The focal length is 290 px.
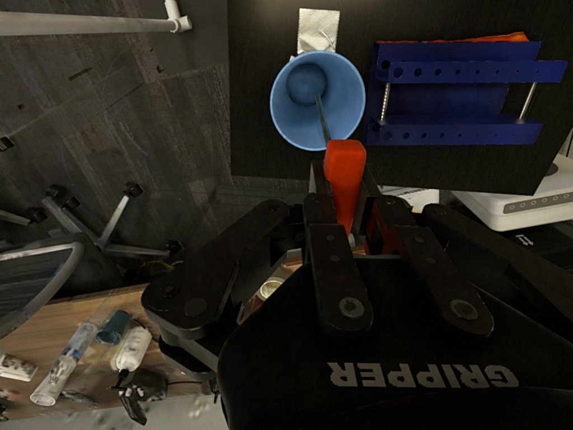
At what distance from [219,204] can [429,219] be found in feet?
5.012

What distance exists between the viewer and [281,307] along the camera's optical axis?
7.3cm

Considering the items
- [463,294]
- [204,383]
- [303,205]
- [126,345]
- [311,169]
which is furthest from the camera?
[204,383]

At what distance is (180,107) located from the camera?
132.2 centimetres

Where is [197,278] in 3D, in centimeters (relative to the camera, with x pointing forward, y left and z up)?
(8.2, 2.5, -1.8)

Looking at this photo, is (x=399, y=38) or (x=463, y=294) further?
(x=399, y=38)

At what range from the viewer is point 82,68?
1.239m

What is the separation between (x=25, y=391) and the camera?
4.129ft

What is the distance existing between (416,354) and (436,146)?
1.457 ft

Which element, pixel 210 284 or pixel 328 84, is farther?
pixel 328 84

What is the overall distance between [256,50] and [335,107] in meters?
0.129

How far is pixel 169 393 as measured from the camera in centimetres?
127.4

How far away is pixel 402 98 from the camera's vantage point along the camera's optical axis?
403 millimetres

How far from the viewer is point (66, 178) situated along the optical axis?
1.499m

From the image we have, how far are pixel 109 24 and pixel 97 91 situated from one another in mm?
697

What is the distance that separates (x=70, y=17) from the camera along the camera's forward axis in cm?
60.5

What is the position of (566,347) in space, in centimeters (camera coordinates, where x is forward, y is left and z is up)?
(6.6, -6.3, -3.0)
